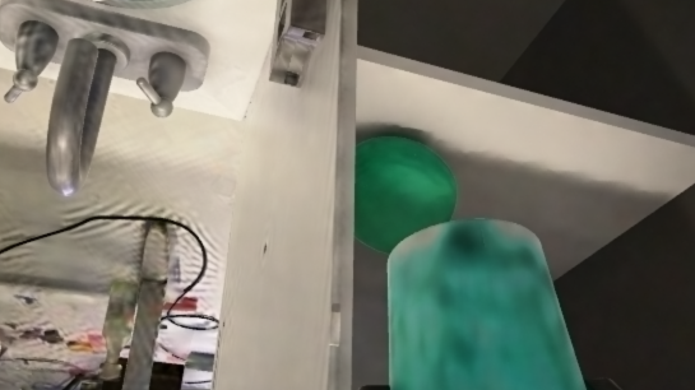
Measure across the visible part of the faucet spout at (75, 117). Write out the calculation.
Actual span: about 9.6 cm
Endpoints: (57, 192), (93, 43)
Apparent span = sqrt((93 - 57)^2 + (192 - 43)^2) = 153 px
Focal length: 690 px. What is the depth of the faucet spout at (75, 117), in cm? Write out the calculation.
Depth = focal length * actual span / apparent span = 690 * 9.6 / 153 = 43.3 cm
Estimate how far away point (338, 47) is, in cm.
32.2
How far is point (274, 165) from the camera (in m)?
0.429
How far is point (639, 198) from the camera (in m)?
0.443
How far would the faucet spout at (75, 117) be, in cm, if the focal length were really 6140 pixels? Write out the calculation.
Depth = focal length * actual span / apparent span = 6140 * 9.6 / 153 = 385.3 cm
